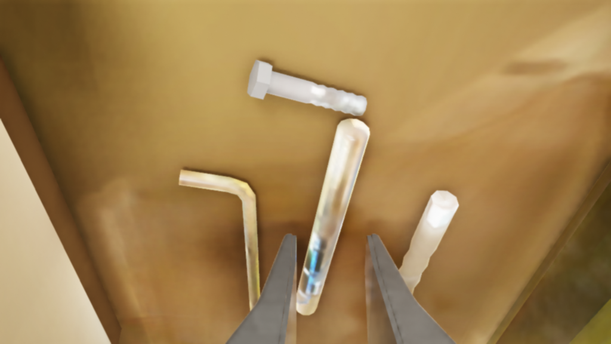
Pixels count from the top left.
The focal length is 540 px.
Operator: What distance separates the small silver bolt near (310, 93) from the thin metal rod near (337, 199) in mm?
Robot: 31 mm
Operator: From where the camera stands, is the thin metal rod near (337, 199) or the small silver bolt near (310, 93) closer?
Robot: the small silver bolt
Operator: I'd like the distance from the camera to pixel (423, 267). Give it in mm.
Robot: 151 mm
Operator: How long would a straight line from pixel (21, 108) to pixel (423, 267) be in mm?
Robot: 108 mm
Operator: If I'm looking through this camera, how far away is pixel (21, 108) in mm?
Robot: 111 mm
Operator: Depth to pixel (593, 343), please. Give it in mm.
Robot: 199 mm
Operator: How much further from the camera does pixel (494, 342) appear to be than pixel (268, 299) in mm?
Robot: 80 mm
